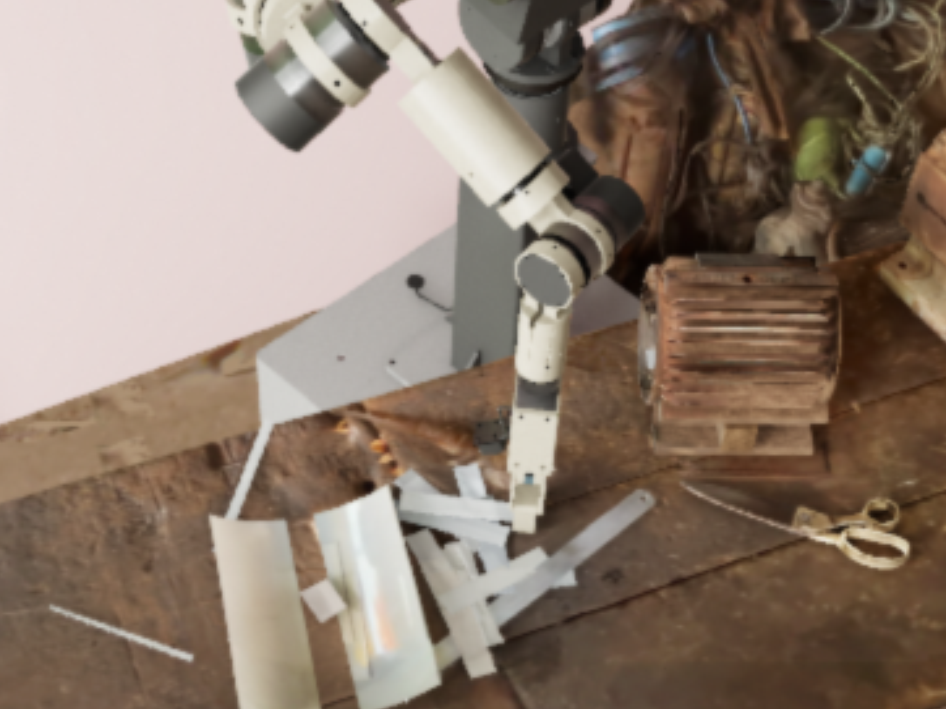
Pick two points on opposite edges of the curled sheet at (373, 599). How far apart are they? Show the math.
Real span: about 7.1 cm
Edges: (345, 607), (417, 588)
Span in pixels = sqrt((417 - 345)^2 + (607 - 588)^2) = 74 px
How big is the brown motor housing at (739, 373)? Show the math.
Real span: about 19.8 cm
Edges: (739, 253), (739, 455)
Span in pixels = 455 - 253 = 202 px
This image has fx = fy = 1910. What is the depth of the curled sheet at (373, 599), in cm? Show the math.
Depth = focal length * real span / span in pixels = 1910 * 7.1 / 74 = 183.3 cm
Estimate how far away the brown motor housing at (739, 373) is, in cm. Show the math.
Depth = focal length * real span / span in pixels = 1910 * 19.8 / 202 = 187.2 cm
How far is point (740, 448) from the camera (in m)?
1.874
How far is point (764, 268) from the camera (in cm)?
182.7
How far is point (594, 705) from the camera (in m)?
1.692
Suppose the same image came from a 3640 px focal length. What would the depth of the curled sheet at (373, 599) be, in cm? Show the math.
Depth = focal length * real span / span in pixels = 3640 * 7.1 / 74 = 349.2 cm
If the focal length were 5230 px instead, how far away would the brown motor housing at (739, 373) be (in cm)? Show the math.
Depth = focal length * real span / span in pixels = 5230 * 19.8 / 202 = 512.6 cm
